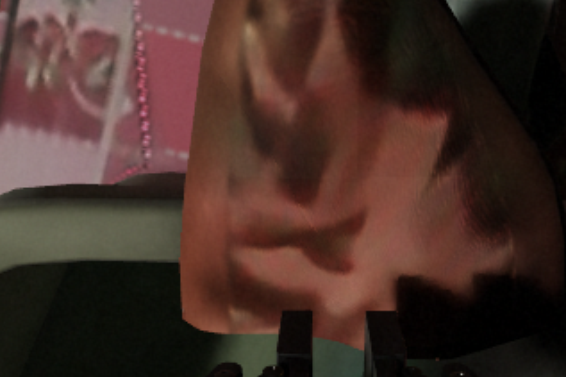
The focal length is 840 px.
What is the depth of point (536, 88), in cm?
49.8
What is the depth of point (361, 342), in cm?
27.9
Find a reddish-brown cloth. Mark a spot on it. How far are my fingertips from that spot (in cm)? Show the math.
Where the fingertips would meet: at (339, 343), depth ≈ 20.5 cm
Reddish-brown cloth: at (309, 24), depth ≈ 24.3 cm
Ahead = object depth − fingertip depth = 24.3 − 20.5 = 3.8 cm
Right of the fingertips ≈ -0.7 cm
Down from the fingertips ≈ -8.8 cm
Distance = √(ahead² + right² + down²) = √(3.8² + (-0.7)² + (-8.8)²) = 9.6 cm
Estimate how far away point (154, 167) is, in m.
0.550
